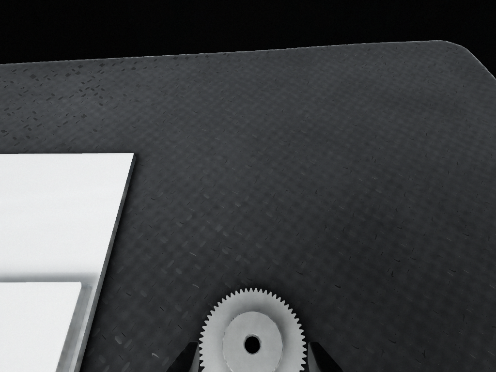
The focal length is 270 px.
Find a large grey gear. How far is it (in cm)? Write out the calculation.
Pixel: (218, 335)
Edges: (205, 330), (303, 330)
Size in pixels = 303 - 205 = 98 px
Actual size ~ 5.8 cm
Distance = focal length * actual size / size in pixels = 270 * 5.8 / 98 = 16.0 cm
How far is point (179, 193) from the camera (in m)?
0.224
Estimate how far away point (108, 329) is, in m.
0.172
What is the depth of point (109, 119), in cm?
26.9
